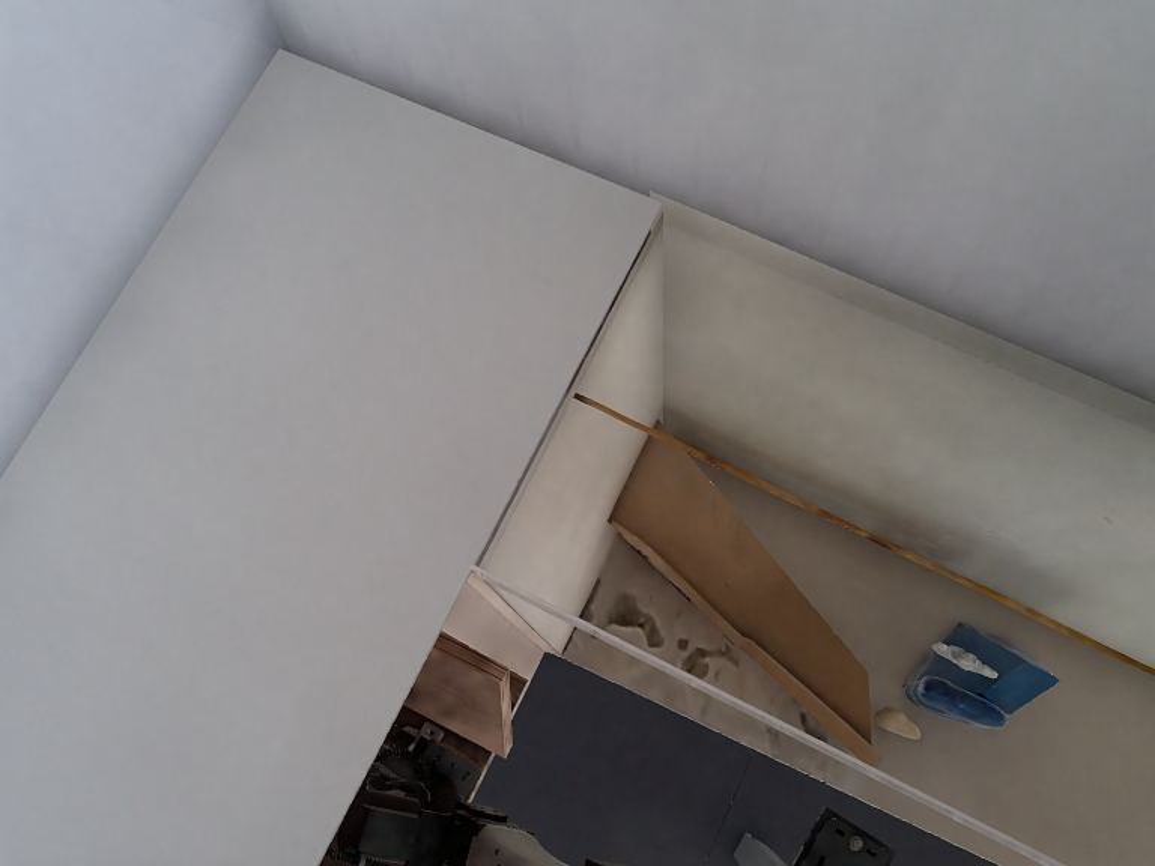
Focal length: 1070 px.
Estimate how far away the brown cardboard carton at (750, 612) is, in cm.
108.2
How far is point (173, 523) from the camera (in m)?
0.689
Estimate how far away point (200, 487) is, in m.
0.695
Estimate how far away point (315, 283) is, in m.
0.732
